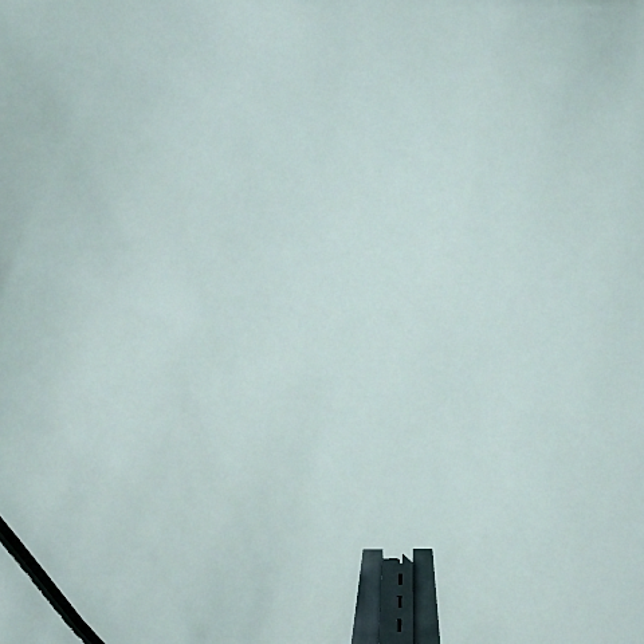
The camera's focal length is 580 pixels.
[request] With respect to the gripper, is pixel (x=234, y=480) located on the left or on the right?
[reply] Pretty sure it's left.
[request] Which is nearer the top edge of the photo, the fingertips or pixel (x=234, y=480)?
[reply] Pixel (x=234, y=480) is nearer the top of the photo than the fingertips.
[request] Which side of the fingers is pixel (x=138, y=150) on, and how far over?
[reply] That's 79mm to the left.
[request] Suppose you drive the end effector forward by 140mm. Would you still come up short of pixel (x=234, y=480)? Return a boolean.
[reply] false
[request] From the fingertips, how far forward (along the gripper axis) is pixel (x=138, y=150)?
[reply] Close to 111mm.
